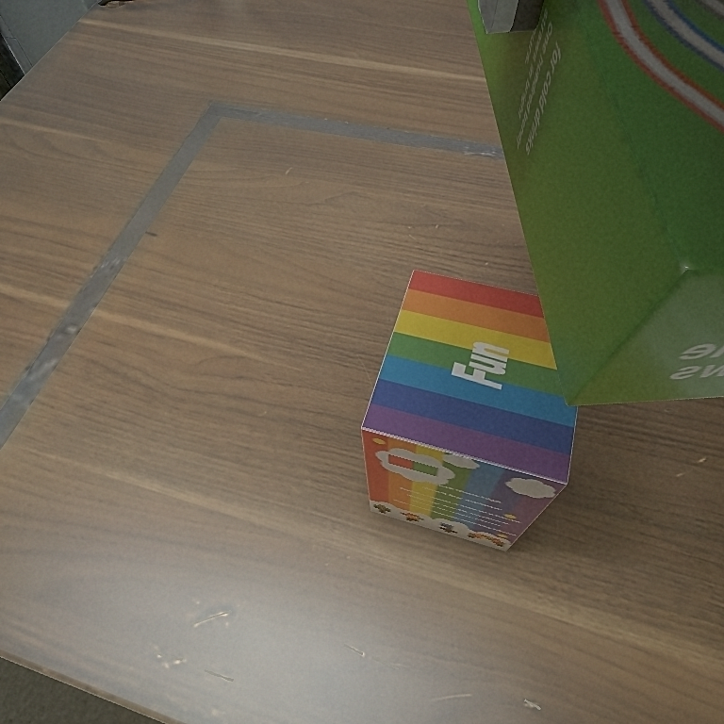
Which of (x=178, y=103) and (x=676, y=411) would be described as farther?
(x=178, y=103)

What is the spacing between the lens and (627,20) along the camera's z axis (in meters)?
0.105

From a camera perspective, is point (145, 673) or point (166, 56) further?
point (166, 56)

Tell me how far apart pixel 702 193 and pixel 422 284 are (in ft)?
0.579

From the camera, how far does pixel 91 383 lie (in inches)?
15.38

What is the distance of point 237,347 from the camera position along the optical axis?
1.312ft

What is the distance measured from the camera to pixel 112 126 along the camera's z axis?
1.730 feet

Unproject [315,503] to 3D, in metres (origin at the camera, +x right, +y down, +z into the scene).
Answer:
(-0.029, 0.087, 0.342)

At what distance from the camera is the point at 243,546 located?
1.086 feet

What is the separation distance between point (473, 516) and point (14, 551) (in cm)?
27.3

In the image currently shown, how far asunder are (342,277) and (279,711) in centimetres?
28.3

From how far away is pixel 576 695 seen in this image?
11.28 inches

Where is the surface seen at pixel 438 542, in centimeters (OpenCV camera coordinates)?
(4.5, 10.6, 32.7)

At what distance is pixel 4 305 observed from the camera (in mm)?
428

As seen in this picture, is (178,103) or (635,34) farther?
(178,103)

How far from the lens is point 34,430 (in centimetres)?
37.5

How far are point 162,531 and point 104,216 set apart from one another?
10.96 inches

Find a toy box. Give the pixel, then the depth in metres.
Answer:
(491, 403), 0.228 metres
